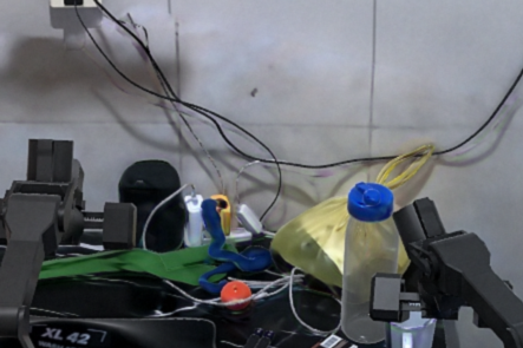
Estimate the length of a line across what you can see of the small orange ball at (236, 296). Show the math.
Actual size ~ 4.5 cm
Opposite edges: (236, 280), (236, 310)
Size in the image = 310 - 280 = 30 px
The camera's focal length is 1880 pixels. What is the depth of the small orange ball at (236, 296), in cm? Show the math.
Distance = focal length * actual size / size in the image = 1880 * 4.5 / 30 = 282.0 cm
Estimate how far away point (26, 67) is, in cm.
286.5
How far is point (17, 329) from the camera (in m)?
2.162
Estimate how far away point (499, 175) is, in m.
3.018
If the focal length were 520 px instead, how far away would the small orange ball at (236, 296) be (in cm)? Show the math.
Distance = focal length * actual size / size in the image = 520 * 4.5 / 30 = 78.0 cm
